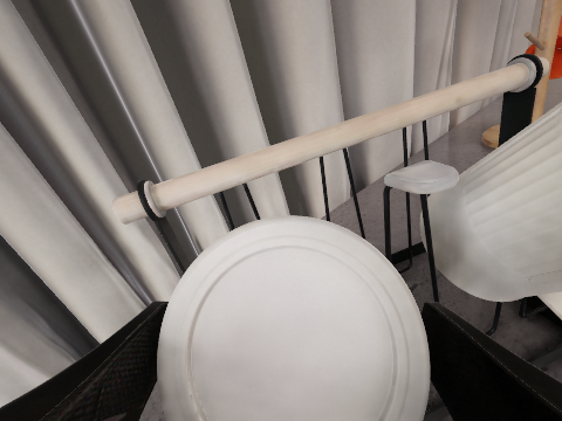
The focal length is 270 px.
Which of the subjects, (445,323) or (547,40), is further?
(547,40)

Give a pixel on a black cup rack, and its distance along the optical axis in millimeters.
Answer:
[205,184], 129 millimeters

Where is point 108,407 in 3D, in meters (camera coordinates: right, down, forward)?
(-0.046, 0.053, 0.072)

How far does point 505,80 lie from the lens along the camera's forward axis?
0.494 feet

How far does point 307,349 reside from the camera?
8.3cm

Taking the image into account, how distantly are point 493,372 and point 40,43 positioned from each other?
390 millimetres

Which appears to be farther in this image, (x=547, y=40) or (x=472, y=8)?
(x=472, y=8)

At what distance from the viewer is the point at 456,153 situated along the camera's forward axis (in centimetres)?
48.0

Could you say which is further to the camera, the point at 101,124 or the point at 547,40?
the point at 547,40

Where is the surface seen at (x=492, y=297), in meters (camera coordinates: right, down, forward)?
(0.125, 0.052, 0.161)

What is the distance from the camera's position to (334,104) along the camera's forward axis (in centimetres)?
35.0

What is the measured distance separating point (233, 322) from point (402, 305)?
53mm

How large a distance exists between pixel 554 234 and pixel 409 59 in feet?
1.303

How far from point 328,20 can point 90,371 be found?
363mm

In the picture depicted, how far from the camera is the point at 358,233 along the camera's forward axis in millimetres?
352

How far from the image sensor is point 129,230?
0.246m

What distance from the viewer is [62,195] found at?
0.828 ft

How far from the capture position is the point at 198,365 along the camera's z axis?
0.083m
